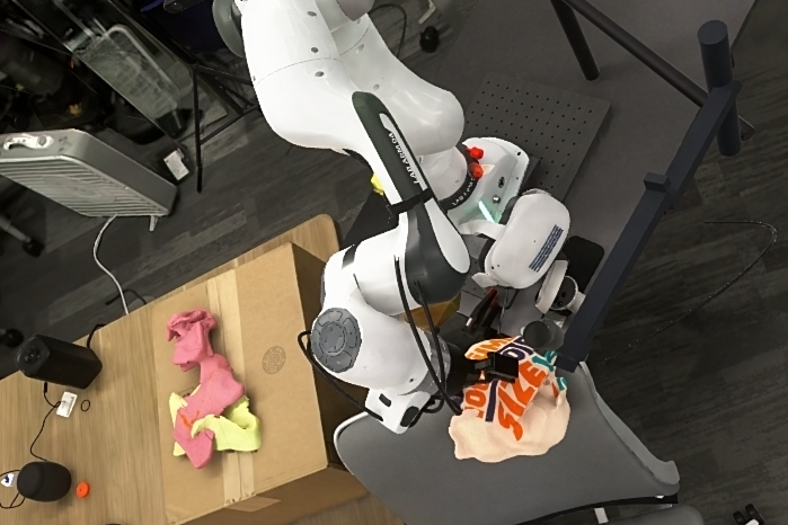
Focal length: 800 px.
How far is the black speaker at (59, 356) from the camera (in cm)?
196.4
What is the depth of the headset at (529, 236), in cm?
142.1
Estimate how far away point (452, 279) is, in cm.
89.8
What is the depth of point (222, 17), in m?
1.019
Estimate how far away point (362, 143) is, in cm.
90.9
